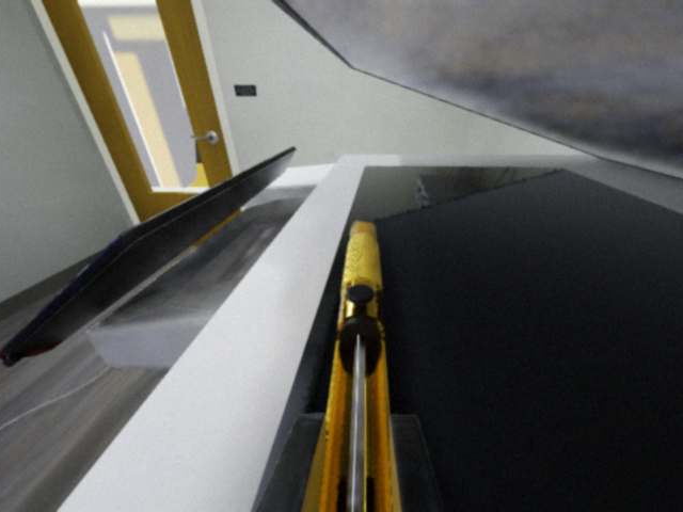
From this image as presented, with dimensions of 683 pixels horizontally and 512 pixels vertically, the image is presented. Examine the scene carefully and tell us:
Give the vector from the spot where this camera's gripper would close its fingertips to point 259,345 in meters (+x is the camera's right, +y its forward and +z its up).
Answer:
(-0.040, 0.057, 0.010)

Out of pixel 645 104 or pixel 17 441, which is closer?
pixel 645 104

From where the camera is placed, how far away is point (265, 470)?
8.2 cm

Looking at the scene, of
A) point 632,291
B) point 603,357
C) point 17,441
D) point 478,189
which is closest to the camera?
point 603,357

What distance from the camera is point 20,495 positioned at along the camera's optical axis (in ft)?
3.232

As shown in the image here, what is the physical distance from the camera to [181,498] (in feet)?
0.263

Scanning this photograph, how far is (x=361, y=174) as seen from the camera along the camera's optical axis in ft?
1.287

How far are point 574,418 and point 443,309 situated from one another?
2.49 inches

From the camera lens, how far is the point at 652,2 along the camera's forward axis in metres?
0.040

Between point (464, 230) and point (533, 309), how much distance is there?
0.317ft

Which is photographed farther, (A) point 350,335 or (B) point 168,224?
(B) point 168,224

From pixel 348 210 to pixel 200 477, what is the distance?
0.218 metres

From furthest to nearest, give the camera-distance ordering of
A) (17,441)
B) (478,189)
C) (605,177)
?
(17,441)
(605,177)
(478,189)

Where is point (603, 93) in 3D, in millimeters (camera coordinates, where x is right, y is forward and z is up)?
(104, 94, 64)

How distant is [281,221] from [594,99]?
0.275 m

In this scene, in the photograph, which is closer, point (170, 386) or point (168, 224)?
point (170, 386)

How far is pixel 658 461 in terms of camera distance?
6.9 centimetres

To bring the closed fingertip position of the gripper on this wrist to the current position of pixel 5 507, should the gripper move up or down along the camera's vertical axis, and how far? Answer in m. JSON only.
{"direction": "down", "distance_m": 0.739}

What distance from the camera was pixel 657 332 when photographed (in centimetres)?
10.8

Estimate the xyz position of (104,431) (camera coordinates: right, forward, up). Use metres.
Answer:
(-0.901, 1.142, -0.680)

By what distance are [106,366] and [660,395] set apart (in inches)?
74.00

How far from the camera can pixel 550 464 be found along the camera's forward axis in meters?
0.073

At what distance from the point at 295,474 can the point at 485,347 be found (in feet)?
0.307

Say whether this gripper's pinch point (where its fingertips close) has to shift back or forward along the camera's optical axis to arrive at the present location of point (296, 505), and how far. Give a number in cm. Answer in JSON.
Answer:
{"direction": "back", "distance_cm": 2.4}

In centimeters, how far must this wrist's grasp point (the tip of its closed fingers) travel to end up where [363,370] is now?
2.2

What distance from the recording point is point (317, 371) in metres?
0.109

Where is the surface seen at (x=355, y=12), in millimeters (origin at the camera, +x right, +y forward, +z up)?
(8, 113, 104)
